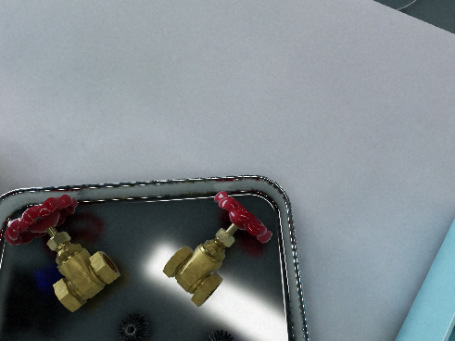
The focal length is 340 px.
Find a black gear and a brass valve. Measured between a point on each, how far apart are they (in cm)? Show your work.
Black gear: at (126, 330), depth ≈ 22.8 cm
Brass valve: at (69, 259), depth ≈ 23.0 cm
Gap in the image plane ≈ 6.2 cm
Depth gap = 23.0 - 22.8 = 0.2 cm
Straight-line distance = sqrt(gap in the image plane^2 + depth gap^2) = sqrt(6.2^2 + 0.2^2) = 6.2 cm
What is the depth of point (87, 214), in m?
0.269
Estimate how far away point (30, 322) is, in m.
0.239
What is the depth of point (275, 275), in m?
0.253
